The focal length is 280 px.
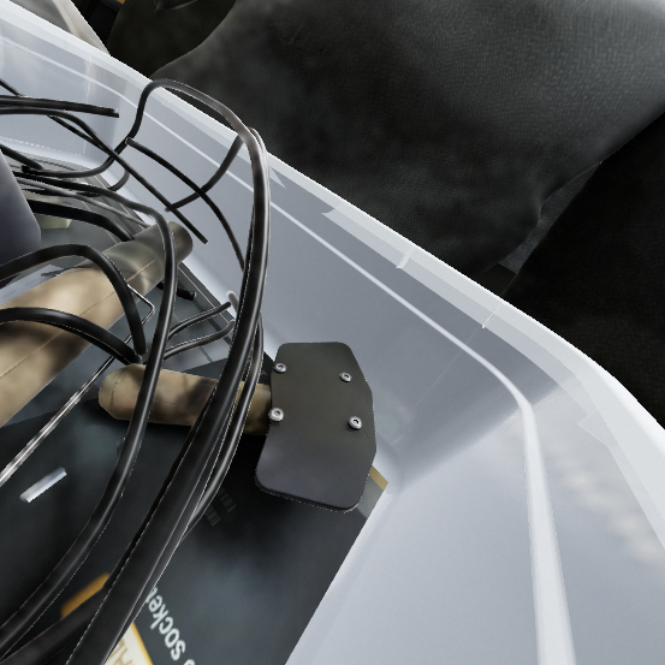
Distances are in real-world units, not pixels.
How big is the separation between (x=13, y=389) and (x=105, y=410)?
0.105 feet

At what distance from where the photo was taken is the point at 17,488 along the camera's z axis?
0.333 ft

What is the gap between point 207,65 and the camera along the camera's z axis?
0.282 m

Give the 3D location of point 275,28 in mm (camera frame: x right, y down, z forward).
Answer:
(-42, -228, 191)

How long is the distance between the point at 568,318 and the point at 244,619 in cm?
22.2

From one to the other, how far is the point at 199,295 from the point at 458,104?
23.9cm

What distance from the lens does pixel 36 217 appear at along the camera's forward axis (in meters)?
0.208

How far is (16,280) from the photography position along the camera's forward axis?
17.4cm

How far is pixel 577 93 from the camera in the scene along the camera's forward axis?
0.161m

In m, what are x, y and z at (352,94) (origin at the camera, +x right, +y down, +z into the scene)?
(0.014, -0.163, 0.177)

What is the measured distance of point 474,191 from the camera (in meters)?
0.186

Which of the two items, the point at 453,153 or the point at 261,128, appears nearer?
the point at 453,153

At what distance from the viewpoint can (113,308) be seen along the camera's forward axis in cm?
16.0

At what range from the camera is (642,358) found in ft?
0.498

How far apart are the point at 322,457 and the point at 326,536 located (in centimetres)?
4.3

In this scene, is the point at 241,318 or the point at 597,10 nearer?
the point at 241,318

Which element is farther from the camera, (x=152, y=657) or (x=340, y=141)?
(x=340, y=141)
